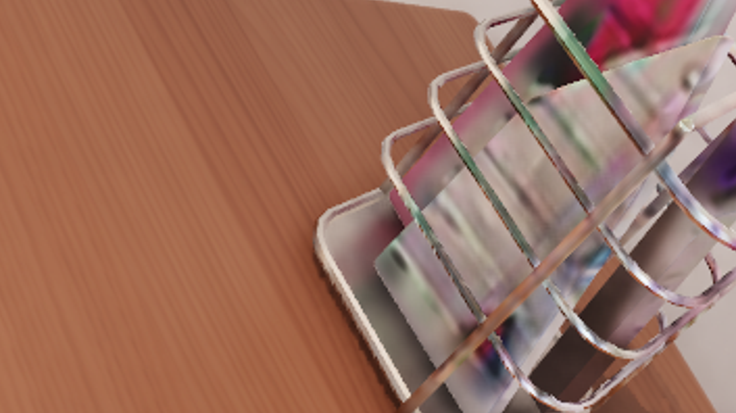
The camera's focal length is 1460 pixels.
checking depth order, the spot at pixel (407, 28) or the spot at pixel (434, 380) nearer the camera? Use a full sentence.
Of the spot at pixel (407, 28) and the spot at pixel (434, 380), the shallower in depth is the spot at pixel (434, 380).
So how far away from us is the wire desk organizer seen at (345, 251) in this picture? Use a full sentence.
Seen from the camera, the wire desk organizer seen at (345, 251) lies at a depth of 0.416 m.
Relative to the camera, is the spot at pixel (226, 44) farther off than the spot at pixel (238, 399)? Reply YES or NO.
YES
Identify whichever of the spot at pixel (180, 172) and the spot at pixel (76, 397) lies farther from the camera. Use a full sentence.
Of the spot at pixel (180, 172) and the spot at pixel (76, 397), the one farther from the camera is the spot at pixel (180, 172).
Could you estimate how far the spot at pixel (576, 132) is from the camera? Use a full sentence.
The range from the camera to the spot at pixel (576, 132) is 0.366 m.
